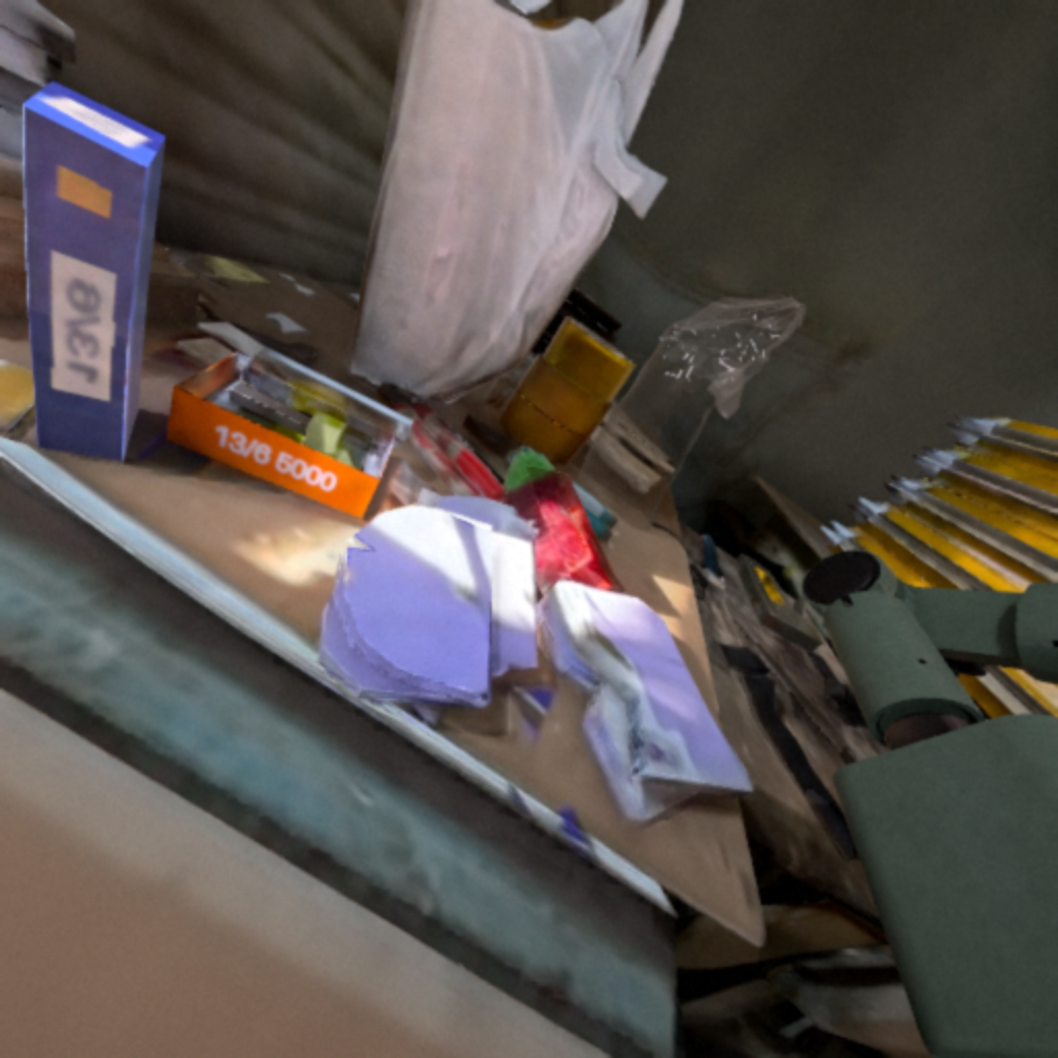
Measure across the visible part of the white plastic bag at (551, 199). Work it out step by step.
Actual size ≈ 19.4 cm
Edges: (380, 172), (644, 215)
Apparent size = sqrt((644 - 380)^2 + (215 - 172)^2) = 267 px
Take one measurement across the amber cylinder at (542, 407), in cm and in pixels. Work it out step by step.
Actual size ≈ 9.4 cm
Edges: (515, 388), (588, 439)
Apparent size = sqrt((588 - 515)^2 + (439 - 388)^2) = 89 px
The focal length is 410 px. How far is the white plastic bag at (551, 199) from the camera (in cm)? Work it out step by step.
Depth = focal length * actual size / apparent size = 410 * 19.4 / 267 = 29.8 cm
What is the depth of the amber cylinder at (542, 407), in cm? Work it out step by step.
Depth = focal length * actual size / apparent size = 410 * 9.4 / 89 = 43.3 cm
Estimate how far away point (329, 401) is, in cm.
22.8
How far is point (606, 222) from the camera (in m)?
0.32
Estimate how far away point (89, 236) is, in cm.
11.9
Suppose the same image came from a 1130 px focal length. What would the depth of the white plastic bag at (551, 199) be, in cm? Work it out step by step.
Depth = focal length * actual size / apparent size = 1130 * 19.4 / 267 = 82.1 cm
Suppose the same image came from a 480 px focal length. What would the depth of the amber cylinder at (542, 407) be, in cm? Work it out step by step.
Depth = focal length * actual size / apparent size = 480 * 9.4 / 89 = 50.7 cm
